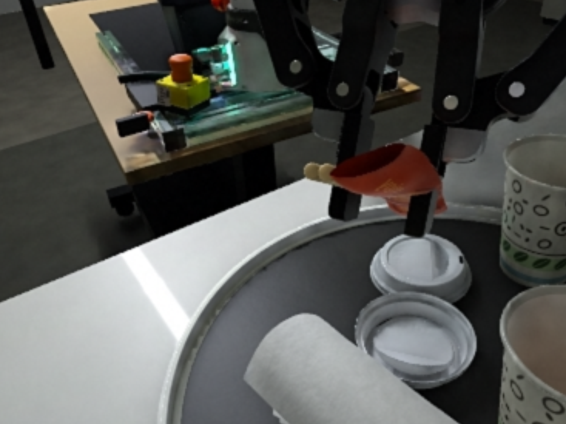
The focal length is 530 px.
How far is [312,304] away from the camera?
18.38 inches

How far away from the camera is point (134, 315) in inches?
19.68

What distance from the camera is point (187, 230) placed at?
605 millimetres

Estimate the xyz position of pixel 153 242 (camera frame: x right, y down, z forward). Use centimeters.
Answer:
(-14.5, 3.5, 59.0)

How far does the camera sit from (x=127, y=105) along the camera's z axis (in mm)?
1088

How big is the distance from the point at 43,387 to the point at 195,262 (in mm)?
185

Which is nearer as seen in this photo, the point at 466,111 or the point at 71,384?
the point at 466,111

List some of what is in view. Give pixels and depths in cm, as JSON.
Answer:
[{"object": "orange utensil packet", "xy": [406, 173], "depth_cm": 14.2}, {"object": "empty paper cup", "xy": [535, 230], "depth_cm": 42.8}, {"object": "white cup lid", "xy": [440, 329], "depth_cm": 43.5}]

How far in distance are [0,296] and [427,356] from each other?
5.852ft

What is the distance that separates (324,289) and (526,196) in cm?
18.6

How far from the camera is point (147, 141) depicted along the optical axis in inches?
37.70

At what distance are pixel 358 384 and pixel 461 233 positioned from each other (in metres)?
0.25

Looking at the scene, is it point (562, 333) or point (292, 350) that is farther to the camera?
point (292, 350)

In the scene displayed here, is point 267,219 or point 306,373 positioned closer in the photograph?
point 306,373

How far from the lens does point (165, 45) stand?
4.506 feet

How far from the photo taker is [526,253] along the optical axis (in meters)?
0.45

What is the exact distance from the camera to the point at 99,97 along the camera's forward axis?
1128 mm

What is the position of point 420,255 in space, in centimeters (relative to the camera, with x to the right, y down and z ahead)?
(12.6, 4.0, 48.7)
